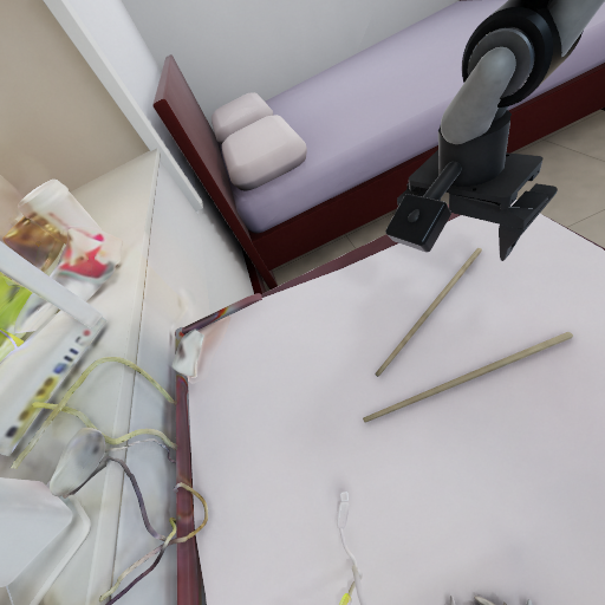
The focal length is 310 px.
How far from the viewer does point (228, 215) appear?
4.330 ft

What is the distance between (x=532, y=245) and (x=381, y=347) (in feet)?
0.814

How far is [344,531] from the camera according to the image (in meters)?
0.288

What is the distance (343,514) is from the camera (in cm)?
28.7

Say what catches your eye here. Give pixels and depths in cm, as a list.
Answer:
- wooden chopstick (472, 260): 42.0 cm
- white router (39, 353): 38.6 cm
- white cable (339, 522): 28.5 cm

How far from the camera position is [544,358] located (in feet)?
1.055

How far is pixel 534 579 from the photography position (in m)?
0.231

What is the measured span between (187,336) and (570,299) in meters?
0.522

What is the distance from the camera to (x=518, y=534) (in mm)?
248

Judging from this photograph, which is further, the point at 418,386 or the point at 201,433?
the point at 201,433

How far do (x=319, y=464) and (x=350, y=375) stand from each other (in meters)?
0.108

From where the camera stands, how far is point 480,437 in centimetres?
29.7

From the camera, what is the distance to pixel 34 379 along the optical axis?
375mm

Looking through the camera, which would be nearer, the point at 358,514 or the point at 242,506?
the point at 358,514

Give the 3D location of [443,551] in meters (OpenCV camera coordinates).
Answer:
(0.118, 0.208, 0.257)

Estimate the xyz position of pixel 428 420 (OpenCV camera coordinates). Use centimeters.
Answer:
(13.2, 12.4, 32.3)

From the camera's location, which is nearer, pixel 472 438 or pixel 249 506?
pixel 472 438
